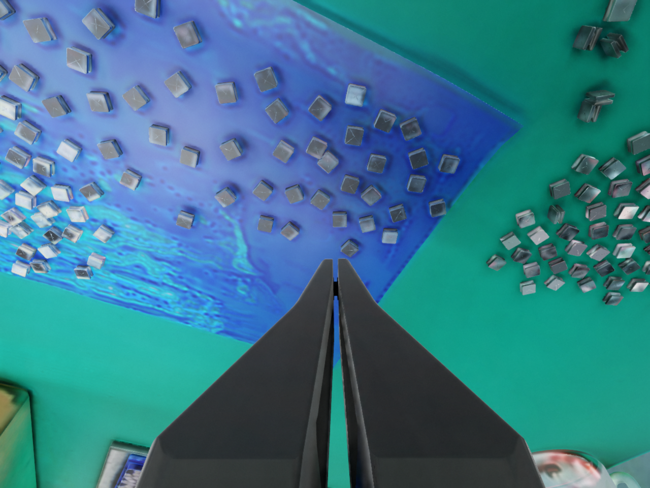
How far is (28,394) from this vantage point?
0.220m

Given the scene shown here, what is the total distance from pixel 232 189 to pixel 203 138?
0.070 ft

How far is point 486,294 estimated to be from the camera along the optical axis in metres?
0.168

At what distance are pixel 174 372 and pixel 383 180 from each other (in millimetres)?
169

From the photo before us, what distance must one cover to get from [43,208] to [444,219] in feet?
0.521

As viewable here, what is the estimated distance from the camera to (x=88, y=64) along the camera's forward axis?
10.9cm

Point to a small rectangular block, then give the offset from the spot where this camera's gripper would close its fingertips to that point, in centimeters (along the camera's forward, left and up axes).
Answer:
(99, 21), offset (-1.8, 6.6, 7.2)

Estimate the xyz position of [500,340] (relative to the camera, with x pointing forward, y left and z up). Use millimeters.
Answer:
(188, -94, -51)

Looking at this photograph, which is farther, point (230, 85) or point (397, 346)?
point (230, 85)

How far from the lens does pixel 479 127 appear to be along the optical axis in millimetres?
118

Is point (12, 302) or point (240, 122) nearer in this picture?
point (240, 122)

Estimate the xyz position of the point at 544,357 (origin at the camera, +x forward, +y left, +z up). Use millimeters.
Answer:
(196, -123, -63)

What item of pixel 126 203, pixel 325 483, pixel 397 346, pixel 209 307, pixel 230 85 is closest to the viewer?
pixel 397 346

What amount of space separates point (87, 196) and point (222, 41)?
0.260 ft

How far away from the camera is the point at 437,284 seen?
0.164 m

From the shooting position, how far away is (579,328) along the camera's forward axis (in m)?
0.181

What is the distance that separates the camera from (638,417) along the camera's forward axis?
0.233m

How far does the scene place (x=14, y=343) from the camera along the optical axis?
0.640 ft
